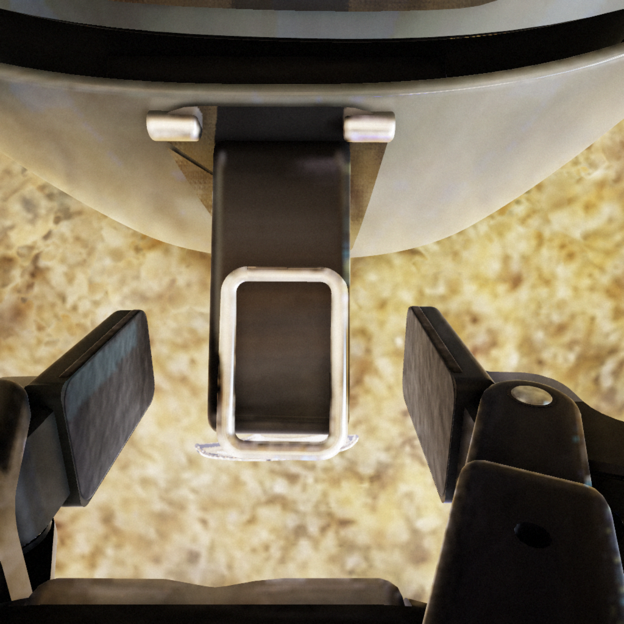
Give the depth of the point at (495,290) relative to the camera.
It's roughly 10.1 inches from the lens.

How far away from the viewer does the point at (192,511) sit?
I'd say 9.7 inches.

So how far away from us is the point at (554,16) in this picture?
That's 3.4 inches.

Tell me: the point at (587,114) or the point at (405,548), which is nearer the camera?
The point at (587,114) sits closer.

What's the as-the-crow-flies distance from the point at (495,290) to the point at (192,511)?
I'd say 7.7 inches.

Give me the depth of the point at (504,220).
Close to 10.3 inches.

